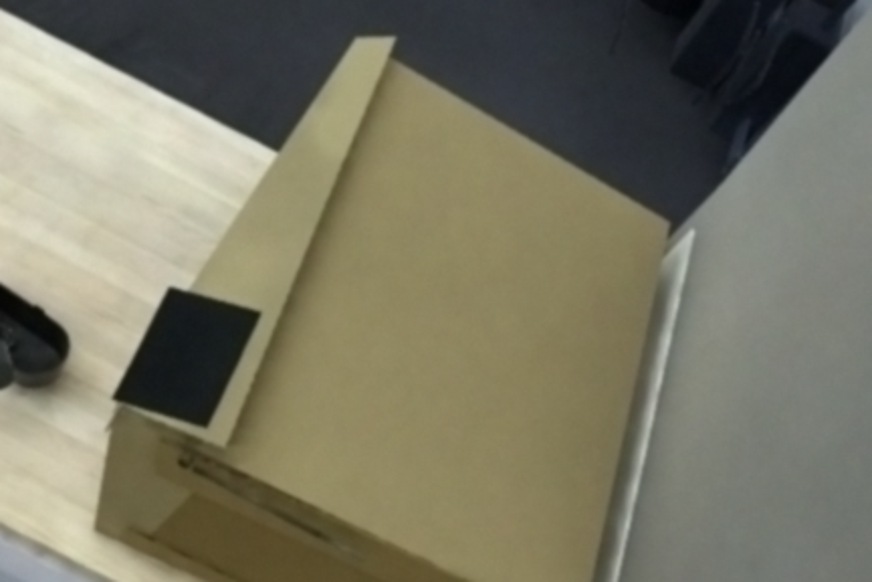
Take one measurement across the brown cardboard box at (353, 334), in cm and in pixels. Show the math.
Actual span ≈ 55.9 cm
Edges: (203, 265), (619, 457)
Apparent span = √((619 - 203)² + (457 - 265)²) = 458 px
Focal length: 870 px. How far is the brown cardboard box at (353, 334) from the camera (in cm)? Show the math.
Depth = focal length · actual span / apparent span = 870 · 55.9 / 458 = 106.2 cm
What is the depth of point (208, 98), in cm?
280.5
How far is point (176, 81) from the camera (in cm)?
280.3
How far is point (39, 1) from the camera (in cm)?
281.8
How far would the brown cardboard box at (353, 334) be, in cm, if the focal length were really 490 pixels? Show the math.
Depth = focal length · actual span / apparent span = 490 · 55.9 / 458 = 59.8 cm
